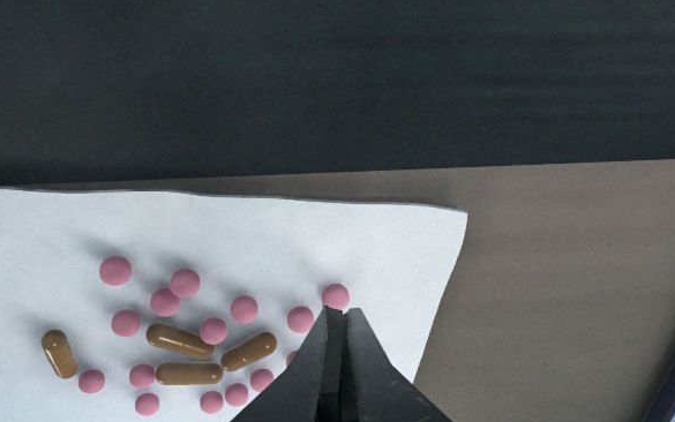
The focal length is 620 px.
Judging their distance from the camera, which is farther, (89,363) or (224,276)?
(89,363)

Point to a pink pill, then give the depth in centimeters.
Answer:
[118, 277], 16.0 centimeters

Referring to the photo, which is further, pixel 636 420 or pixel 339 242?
pixel 636 420

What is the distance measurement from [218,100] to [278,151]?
1.9 centimetres

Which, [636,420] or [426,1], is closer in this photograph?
[426,1]

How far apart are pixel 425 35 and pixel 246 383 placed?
136mm

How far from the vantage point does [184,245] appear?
16.1 cm

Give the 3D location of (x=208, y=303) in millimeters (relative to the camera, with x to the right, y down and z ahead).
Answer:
(-37, 27, 179)

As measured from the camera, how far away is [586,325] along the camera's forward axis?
0.660 ft

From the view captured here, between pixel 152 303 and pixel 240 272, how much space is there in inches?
0.99

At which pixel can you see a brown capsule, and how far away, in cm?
(164, 337), 18.1 cm

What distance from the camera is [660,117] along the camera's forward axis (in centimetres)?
14.2

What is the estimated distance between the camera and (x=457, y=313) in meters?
0.193

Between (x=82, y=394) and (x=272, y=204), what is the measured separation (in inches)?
4.40

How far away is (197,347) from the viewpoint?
18.5cm

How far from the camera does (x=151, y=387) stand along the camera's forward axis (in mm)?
210

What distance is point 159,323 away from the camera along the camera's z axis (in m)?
0.182

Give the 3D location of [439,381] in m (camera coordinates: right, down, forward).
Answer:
(0.036, 0.061, 0.221)

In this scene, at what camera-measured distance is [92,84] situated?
0.130 meters
